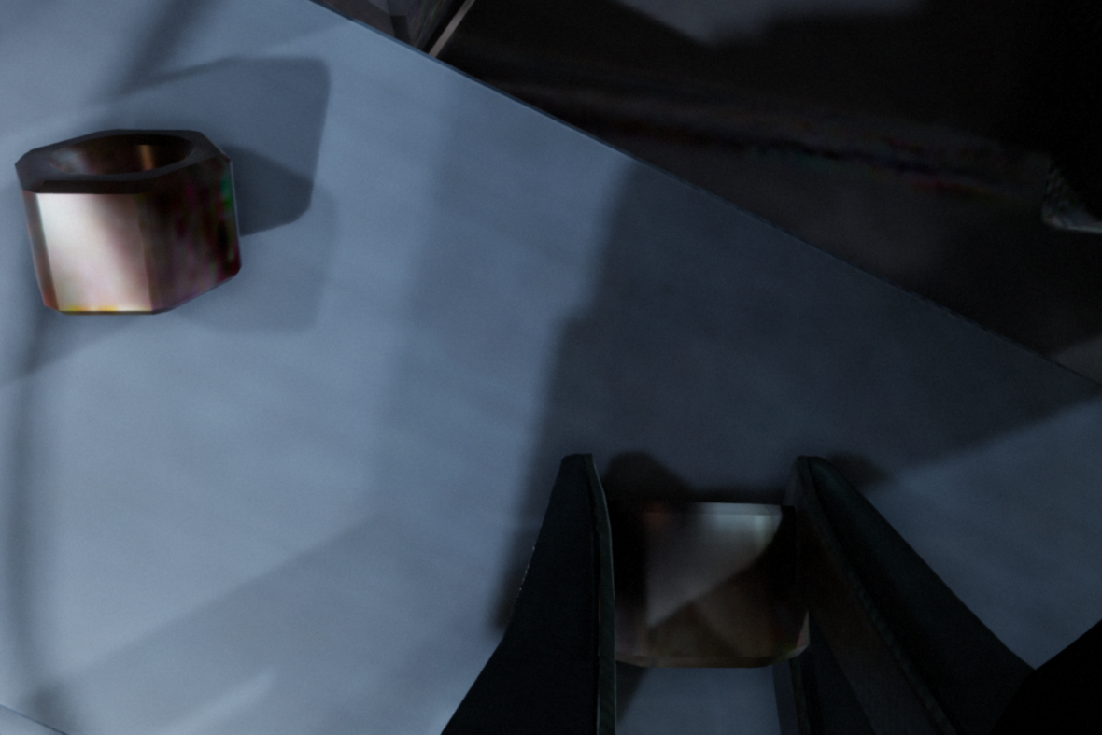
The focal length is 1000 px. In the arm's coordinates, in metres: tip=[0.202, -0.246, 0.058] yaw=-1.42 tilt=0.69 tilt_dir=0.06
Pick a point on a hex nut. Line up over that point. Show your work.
Hex nut: pixel (159, 217)
Spot straight below the gripper: (664, 484)
Offset right in the picture: about -0.055 m
Offset up in the picture: about 0.032 m
Picture right, in the arm's axes = (cos(yaw), sin(yaw)) = (cos(-1.42), sin(-1.42)) = (0.150, -0.989)
Picture up, in the arm's axes = (-sin(yaw), cos(yaw)) = (0.989, 0.150)
Move = offset right * picture right + offset up * picture up = -0.055 * (0.150, -0.989) + 0.032 * (0.989, 0.150) = (0.023, 0.059) m
New position = tip + move = (0.202, -0.246) + (0.023, 0.059) = (0.225, -0.187) m
Distance to move = sqrt(0.023^2 + 0.059^2) = 0.063 m
Lined up to begin with (within 0.02 m)? 0.063 >= 0.02, so no
